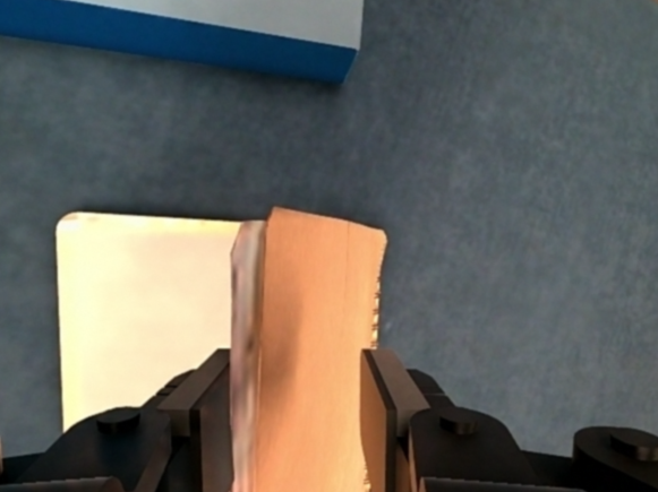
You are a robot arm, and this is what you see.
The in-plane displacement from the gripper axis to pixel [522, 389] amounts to 4.8 inches to the right and 2.3 inches down.
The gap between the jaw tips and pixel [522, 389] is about 8.3 inches.
